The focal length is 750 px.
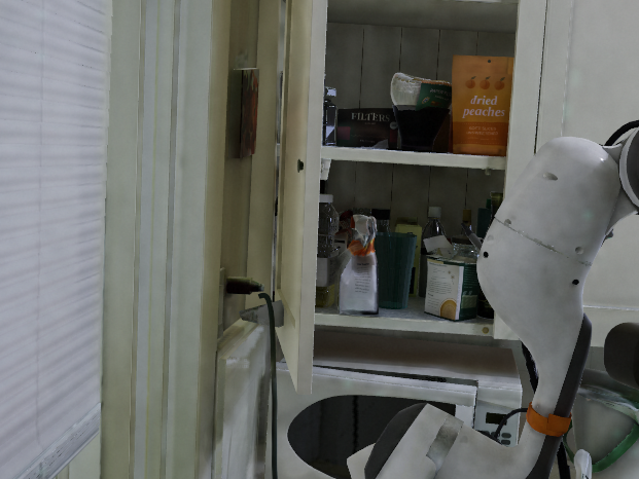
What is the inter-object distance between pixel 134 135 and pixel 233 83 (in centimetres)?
21.4

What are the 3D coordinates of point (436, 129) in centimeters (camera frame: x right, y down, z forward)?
(22.3, -21.0, 141.2)

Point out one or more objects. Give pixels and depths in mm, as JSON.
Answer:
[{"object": "black coffee dripper", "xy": [423, 138], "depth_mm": 1409}, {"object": "crumpled bag", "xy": [361, 275], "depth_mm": 1375}]

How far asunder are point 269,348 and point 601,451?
0.662 meters

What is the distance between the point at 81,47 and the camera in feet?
2.664

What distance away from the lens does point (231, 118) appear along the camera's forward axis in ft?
3.767

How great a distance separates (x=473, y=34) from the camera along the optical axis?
1586 mm

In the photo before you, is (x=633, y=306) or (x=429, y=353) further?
(x=429, y=353)

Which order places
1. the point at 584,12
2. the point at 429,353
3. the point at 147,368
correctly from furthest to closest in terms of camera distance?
the point at 429,353 > the point at 584,12 > the point at 147,368

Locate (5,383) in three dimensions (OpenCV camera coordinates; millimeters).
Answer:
(-281, 130, 707)

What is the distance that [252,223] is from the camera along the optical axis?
4.439ft

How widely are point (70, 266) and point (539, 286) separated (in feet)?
1.604

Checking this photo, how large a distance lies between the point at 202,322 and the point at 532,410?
0.462 m

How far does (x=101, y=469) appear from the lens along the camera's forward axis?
1.039 metres

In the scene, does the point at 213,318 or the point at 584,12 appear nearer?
the point at 213,318

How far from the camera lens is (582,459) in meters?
1.313

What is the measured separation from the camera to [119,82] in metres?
0.975

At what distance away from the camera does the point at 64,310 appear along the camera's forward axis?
81.7 cm
